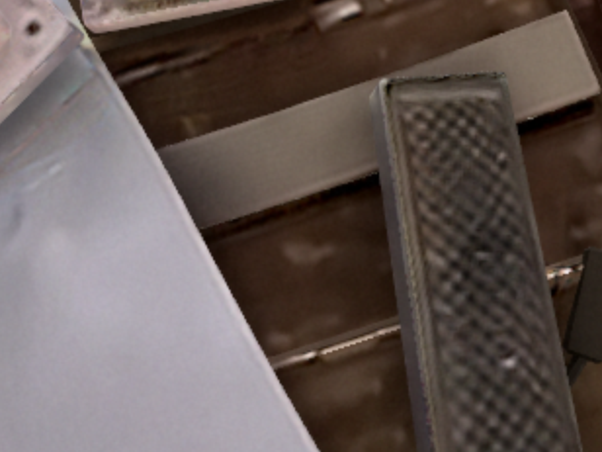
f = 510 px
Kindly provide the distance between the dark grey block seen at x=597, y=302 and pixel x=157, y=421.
11 cm
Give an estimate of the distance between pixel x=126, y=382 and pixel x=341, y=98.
8 cm
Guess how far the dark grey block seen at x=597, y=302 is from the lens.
13 cm
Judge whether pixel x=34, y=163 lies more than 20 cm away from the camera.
no
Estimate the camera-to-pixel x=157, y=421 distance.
12 cm
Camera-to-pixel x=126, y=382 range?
12 cm
